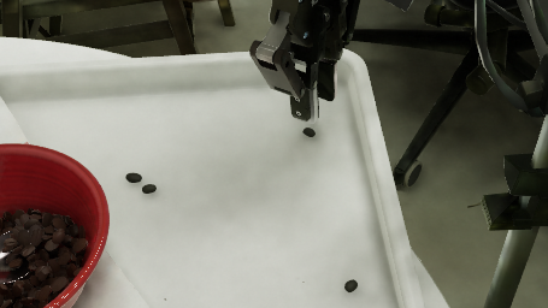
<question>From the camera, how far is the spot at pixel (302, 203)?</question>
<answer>58 cm.</answer>
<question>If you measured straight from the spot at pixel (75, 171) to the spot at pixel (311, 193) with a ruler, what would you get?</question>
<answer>18 cm.</answer>
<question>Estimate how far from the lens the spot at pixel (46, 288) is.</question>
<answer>50 cm.</answer>
